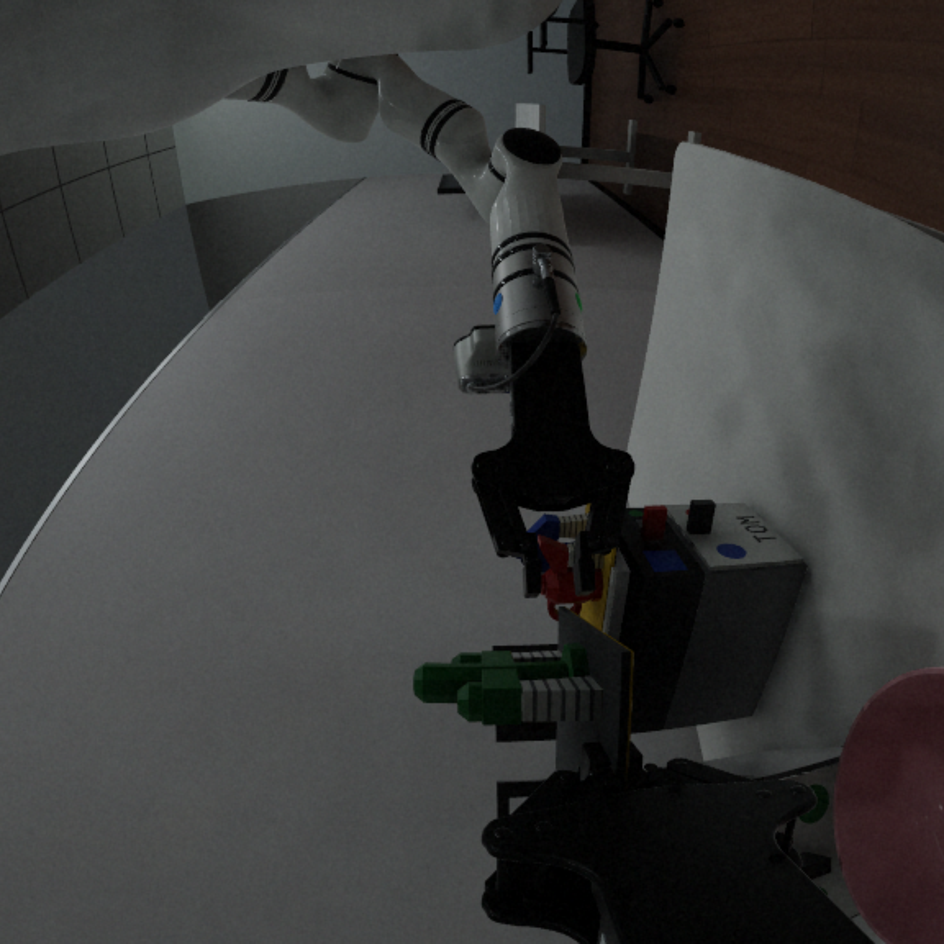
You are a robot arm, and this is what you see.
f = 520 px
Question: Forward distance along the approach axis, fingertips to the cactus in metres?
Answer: 0.006

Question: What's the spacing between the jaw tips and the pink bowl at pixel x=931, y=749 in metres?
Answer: 0.216

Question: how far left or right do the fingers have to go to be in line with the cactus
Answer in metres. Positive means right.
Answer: -0.041

